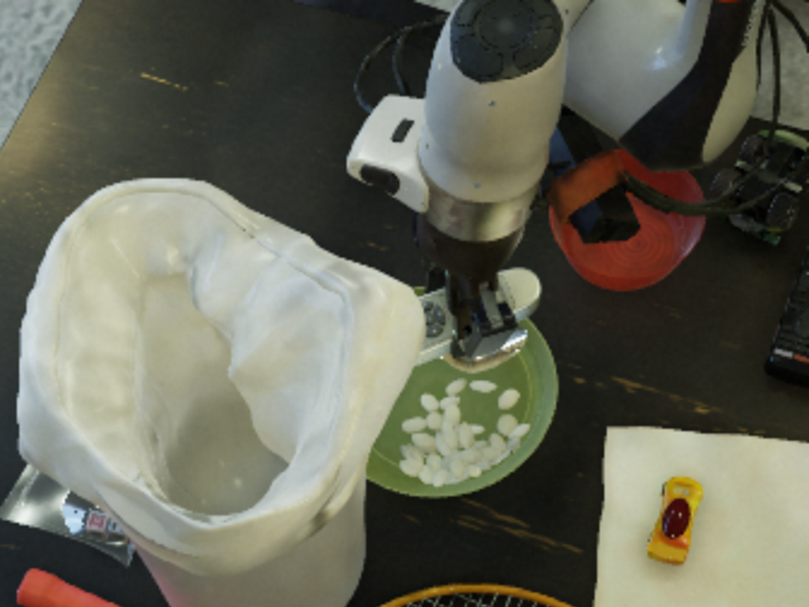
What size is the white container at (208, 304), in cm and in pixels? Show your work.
Actual size: about 25.0 cm
Edge pixels: (31, 292), (365, 463)
Size in pixels = sqrt((365 - 31)^2 + (463 - 292)^2) = 375 px
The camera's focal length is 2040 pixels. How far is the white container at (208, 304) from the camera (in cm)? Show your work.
Depth = focal length * actual size / size in pixels = 2040 * 25.0 / 375 = 136.0 cm
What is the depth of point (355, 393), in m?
1.229
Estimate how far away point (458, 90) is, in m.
1.262
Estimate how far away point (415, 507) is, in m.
1.570
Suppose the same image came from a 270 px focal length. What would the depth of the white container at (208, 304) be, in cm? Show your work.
Depth = focal length * actual size / size in pixels = 270 * 25.0 / 375 = 18.0 cm
